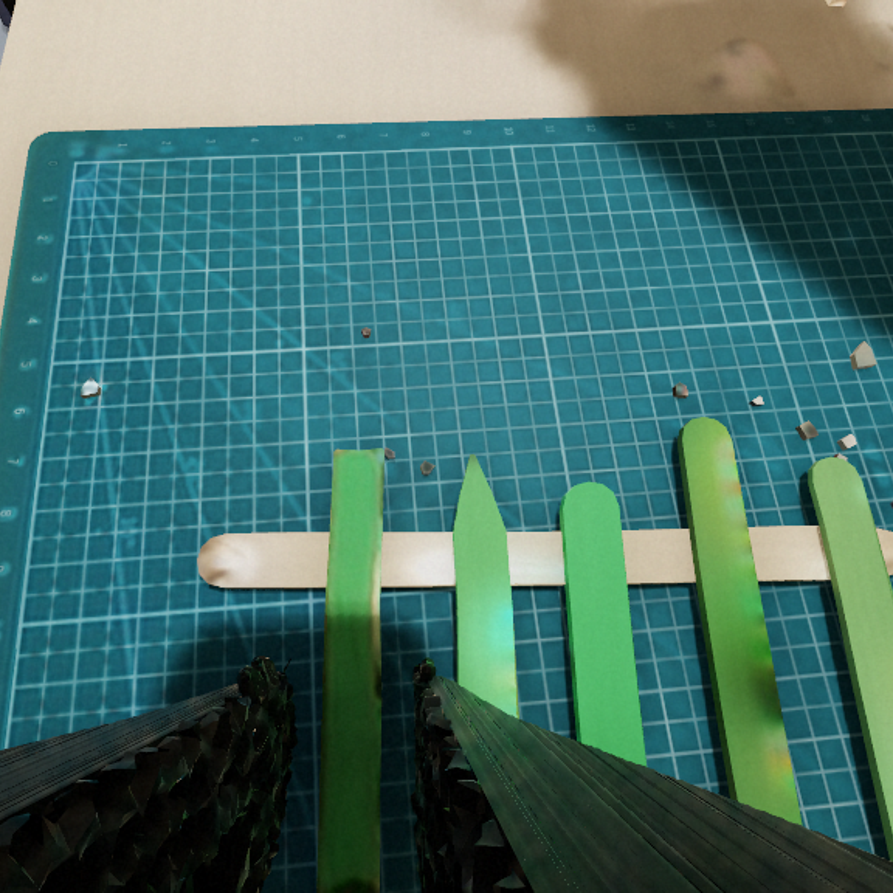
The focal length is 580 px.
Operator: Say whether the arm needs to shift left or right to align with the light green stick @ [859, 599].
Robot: It's right for the light green stick @ [859, 599].
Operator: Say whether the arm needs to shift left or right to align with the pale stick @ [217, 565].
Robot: It's left for the pale stick @ [217, 565].
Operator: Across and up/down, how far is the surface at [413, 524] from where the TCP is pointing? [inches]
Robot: You'd go 0.4 inches right and 0.9 inches up.
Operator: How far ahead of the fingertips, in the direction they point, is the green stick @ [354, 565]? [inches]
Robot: About 0.6 inches along the axis.
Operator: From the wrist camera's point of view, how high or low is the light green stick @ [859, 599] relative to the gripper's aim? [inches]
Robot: Nudge it 0.5 inches up.
